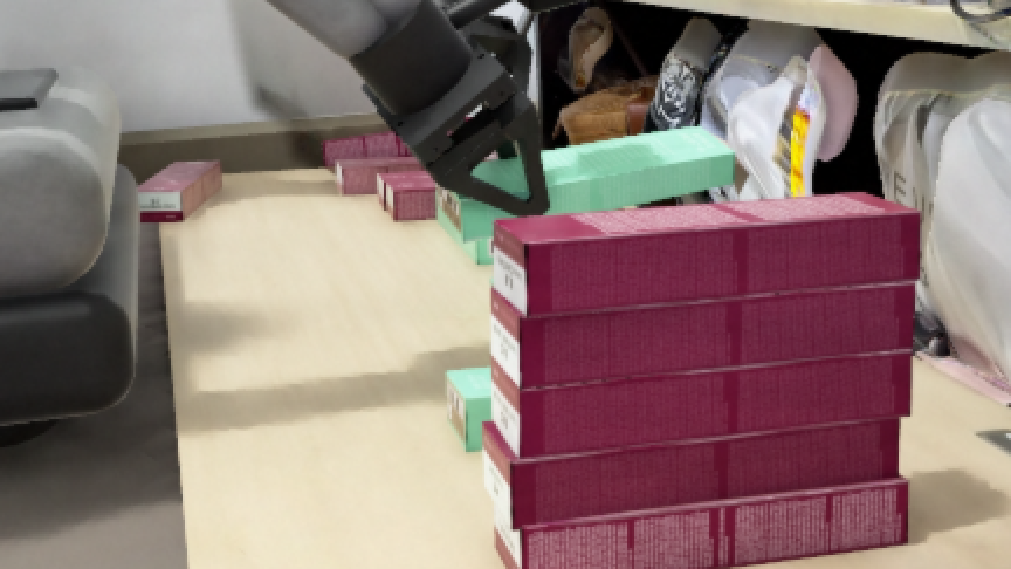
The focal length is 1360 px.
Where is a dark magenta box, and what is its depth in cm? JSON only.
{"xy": [661, 415], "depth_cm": 54.7}
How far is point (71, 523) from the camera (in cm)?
71.4
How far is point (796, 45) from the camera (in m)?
1.07
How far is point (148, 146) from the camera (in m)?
1.51
